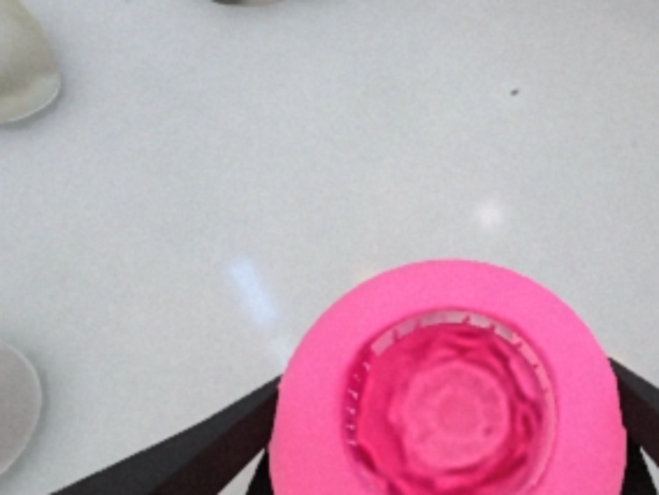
The z-distance from the camera to point column 500, row 303 is 92 mm.
Relative to the camera, the pink round mold at column 411, row 377 sits at a depth of 101 mm.
The camera depth at point column 370, row 321 is 100 mm.
From where the picture was taken, point column 402, row 449 is about 94 mm away.
The distance from the pink round mold at column 411, row 377 to point column 500, row 303 is 28 mm.
Point column 432, row 403 lies at roughly 97 mm from the camera.
